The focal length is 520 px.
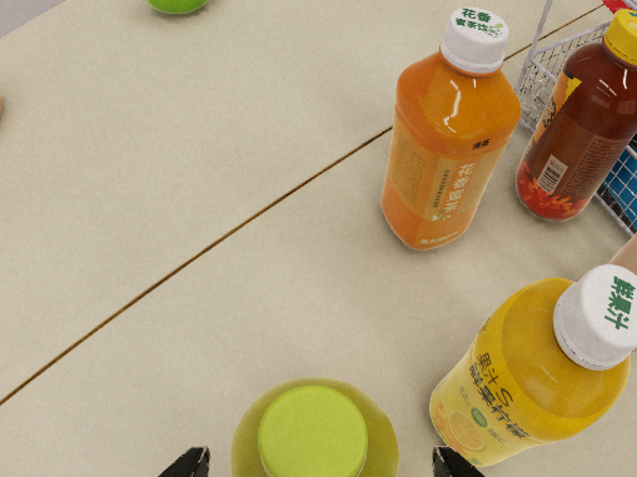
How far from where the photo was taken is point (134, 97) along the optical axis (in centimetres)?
42.3

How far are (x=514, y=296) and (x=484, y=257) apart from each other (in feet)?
0.516

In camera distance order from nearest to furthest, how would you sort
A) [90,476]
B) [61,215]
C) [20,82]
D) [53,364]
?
[90,476] → [53,364] → [61,215] → [20,82]

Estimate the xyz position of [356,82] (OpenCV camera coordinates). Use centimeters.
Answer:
(3.1, -13.3, 42.7)

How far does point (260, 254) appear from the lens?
13.46 inches

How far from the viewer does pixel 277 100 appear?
1.363ft

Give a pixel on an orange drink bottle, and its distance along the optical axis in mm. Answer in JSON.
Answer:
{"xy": [437, 99], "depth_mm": 236}

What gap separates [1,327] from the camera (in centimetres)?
31.5

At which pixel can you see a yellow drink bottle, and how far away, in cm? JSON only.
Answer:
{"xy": [511, 402], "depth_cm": 17.2}

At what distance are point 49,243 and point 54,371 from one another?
3.93 inches

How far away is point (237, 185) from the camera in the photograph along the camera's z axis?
1.217 ft

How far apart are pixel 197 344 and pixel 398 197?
0.152 m

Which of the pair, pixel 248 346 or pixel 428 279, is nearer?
pixel 248 346

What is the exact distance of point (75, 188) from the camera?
0.374m

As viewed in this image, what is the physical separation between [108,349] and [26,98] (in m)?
0.282

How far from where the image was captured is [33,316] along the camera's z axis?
0.319 metres

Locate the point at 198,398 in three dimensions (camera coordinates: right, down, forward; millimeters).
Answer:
(-72, 94, 292)

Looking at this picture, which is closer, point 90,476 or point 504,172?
point 90,476

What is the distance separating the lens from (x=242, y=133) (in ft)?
1.304
